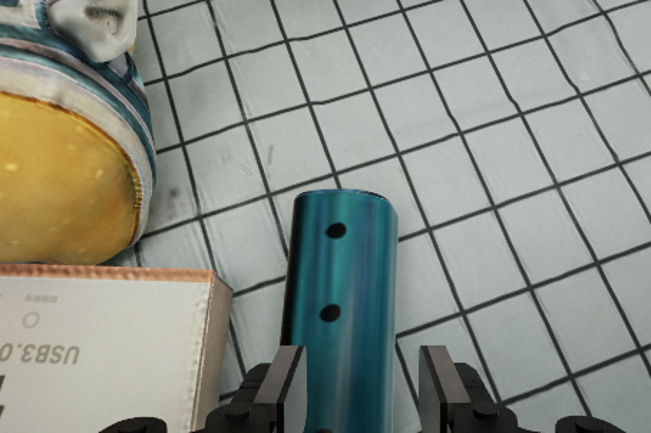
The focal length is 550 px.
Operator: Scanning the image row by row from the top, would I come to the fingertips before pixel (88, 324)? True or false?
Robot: False.
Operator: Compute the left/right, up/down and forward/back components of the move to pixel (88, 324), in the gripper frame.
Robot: Left 119 mm, down 12 mm, forward 90 mm.
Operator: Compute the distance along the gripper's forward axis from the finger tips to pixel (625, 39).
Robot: 199 mm.
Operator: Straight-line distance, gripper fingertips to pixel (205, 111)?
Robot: 220 mm.
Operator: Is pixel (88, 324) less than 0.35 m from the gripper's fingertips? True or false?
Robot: True.
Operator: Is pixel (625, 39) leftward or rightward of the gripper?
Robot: Right.
